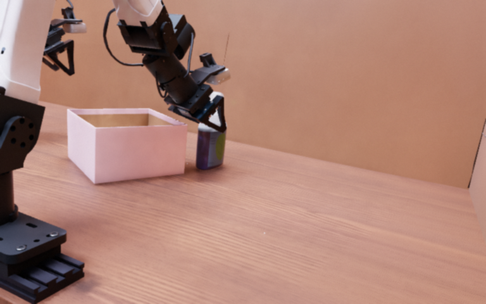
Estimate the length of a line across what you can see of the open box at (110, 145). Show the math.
Real span ≈ 24.7 cm
Endpoints: (67, 146), (185, 145)
Apparent span = √((185 - 67)² + (146 - 145)²) = 118 px
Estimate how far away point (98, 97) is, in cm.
138.0
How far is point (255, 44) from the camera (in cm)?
110.2
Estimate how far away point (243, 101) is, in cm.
114.0
